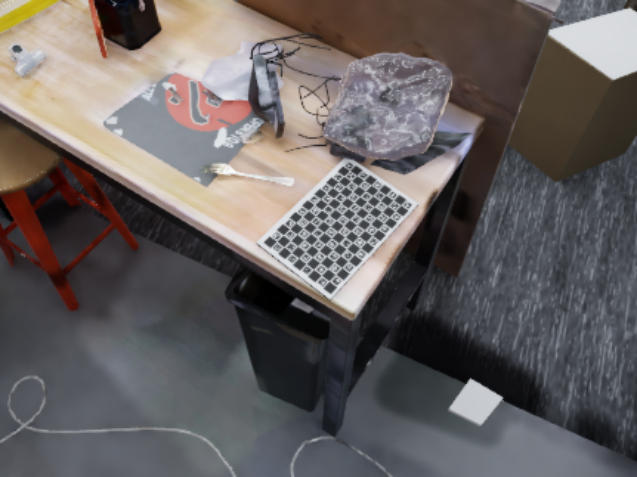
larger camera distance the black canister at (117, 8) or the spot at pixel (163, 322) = the spot at pixel (163, 322)
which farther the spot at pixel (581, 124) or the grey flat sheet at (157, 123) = the spot at pixel (581, 124)
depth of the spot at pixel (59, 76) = 156 centimetres
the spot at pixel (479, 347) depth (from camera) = 228 centimetres
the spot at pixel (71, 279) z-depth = 237 centimetres
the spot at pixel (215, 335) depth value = 228 centimetres
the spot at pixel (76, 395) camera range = 216 centimetres
